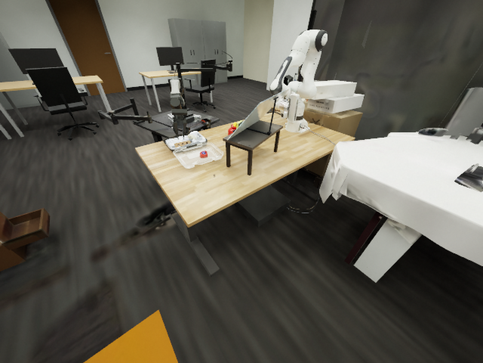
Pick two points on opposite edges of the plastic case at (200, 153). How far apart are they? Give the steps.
Physical span ≈ 37.3 cm
Edges: (170, 150), (222, 156)
Apparent span = √((222 - 170)² + (156 - 150)²) = 52 px
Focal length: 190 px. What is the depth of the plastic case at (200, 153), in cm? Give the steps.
Distance = focal length · physical span / apparent span = 190 · 37.3 / 52 = 136.3 cm
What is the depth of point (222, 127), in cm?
173.6
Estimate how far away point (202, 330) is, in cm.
111.2
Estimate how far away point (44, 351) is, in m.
1.029
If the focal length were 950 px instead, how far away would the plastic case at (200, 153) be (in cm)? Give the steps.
Distance = focal length · physical span / apparent span = 950 · 37.3 / 52 = 681.4 cm
